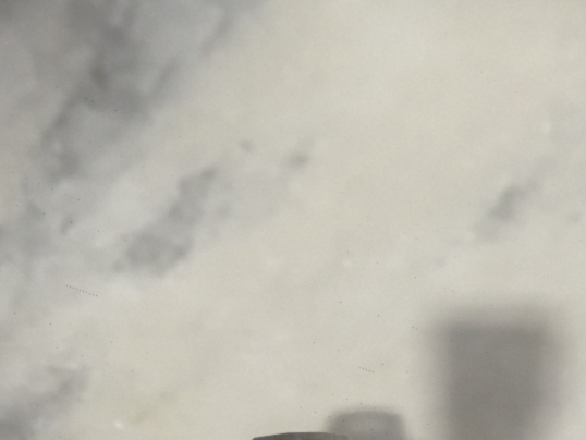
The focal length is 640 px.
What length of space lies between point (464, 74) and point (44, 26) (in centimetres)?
8.7

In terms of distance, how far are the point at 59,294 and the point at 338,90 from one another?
8.2 cm

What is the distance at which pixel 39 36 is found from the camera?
0.449 feet

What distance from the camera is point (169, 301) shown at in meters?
0.156

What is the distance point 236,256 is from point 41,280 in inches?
1.86

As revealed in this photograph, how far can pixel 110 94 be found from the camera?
14.0 cm

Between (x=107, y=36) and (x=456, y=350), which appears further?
(x=456, y=350)

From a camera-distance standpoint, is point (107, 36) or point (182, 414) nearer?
point (107, 36)

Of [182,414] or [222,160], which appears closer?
[222,160]

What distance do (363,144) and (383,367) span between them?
0.057 meters

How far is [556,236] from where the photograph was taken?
0.149 metres

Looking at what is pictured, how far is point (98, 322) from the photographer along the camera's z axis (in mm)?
158

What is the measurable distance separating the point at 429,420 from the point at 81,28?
4.92 inches

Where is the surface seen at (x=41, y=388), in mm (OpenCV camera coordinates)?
(-65, 44, 164)

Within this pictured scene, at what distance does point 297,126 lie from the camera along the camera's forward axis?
14.2 centimetres

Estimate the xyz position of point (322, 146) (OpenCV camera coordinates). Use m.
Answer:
(0.007, -0.016, 0.143)

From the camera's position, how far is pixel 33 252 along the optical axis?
15.2 cm

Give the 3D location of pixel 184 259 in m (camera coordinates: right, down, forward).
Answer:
(-0.025, 0.010, 0.152)

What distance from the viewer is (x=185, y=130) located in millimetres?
143

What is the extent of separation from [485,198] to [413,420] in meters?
0.062

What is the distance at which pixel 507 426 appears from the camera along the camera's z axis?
166 mm
